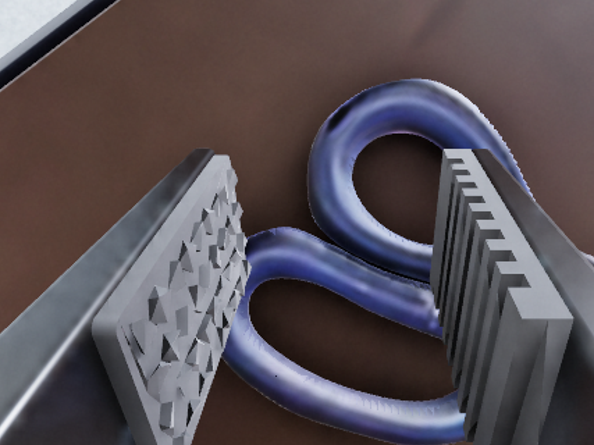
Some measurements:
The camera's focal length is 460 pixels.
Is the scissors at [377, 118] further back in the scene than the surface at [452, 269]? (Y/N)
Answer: Y
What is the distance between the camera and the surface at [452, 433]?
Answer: Approximately 9.5 centimeters
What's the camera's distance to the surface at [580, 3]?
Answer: Approximately 10.8 centimeters
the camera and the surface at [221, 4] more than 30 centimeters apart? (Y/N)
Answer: N
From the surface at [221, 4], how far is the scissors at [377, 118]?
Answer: Approximately 4.4 centimeters
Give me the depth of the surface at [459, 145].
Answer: Approximately 9.8 centimeters
